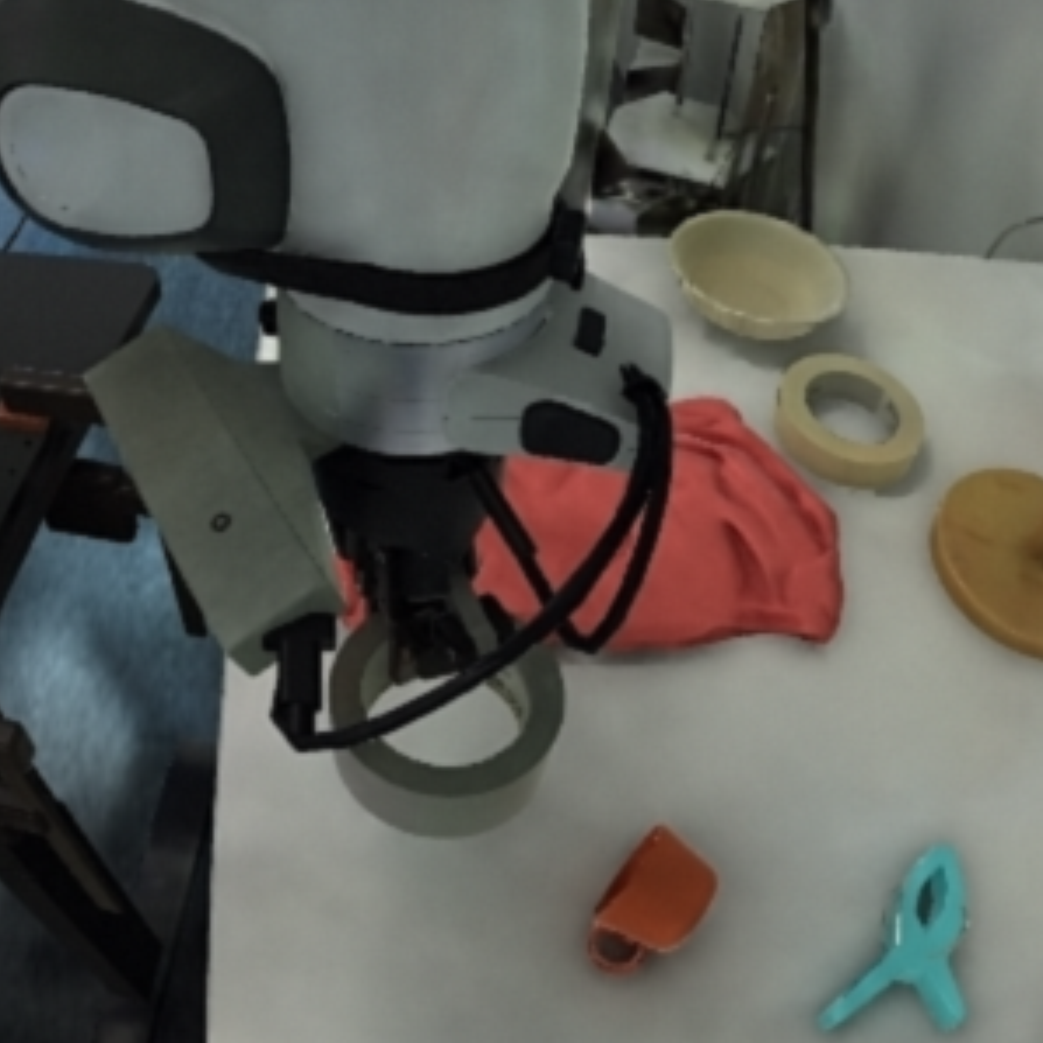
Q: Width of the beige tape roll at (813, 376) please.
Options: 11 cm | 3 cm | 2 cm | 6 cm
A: 11 cm
